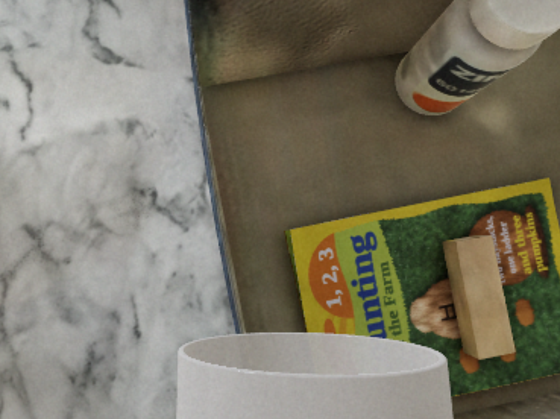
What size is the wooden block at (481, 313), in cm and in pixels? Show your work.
True span ≈ 7.7 cm
Edge pixels: (466, 237), (490, 356)
Span in pixels = √((490 - 466)² + (356 - 237)²) = 121 px
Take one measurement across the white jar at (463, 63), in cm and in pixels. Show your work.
True span ≈ 5.1 cm
Edge pixels: (428, 28), (487, 86)
Span in pixels = √((487 - 428)² + (86 - 28)²) = 83 px
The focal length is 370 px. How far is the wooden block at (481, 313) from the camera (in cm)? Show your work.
Depth = focal length × true span / span in pixels = 370 × 7.7 / 121 = 23.5 cm
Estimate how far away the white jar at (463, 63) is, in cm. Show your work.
Depth = focal length × true span / span in pixels = 370 × 5.1 / 83 = 22.7 cm
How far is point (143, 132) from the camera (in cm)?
27.5
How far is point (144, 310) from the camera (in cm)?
25.9
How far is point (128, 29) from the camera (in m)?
0.284
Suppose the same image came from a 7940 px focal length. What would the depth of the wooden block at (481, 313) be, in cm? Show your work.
Depth = focal length × true span / span in pixels = 7940 × 7.7 / 121 = 505.3 cm
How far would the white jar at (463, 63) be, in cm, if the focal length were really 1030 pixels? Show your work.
Depth = focal length × true span / span in pixels = 1030 × 5.1 / 83 = 63.3 cm
